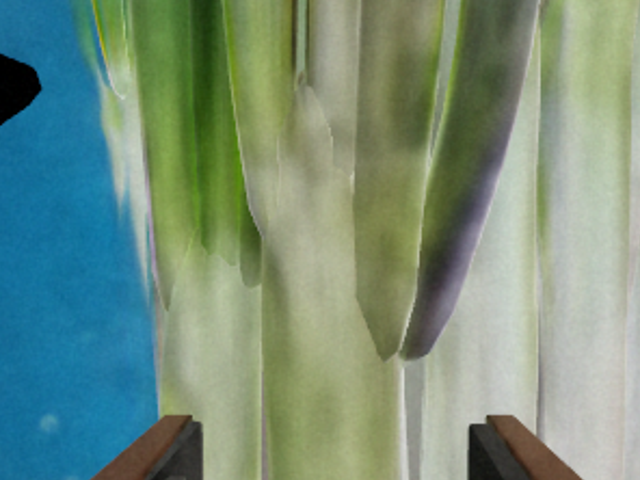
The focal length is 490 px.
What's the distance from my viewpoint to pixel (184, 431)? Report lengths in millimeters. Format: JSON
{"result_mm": 71}

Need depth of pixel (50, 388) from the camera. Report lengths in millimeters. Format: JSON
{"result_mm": 240}

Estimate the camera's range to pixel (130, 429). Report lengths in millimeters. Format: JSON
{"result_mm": 239}

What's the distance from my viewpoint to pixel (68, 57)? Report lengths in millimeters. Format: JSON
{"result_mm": 236}

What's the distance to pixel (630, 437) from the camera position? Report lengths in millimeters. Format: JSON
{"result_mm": 164}

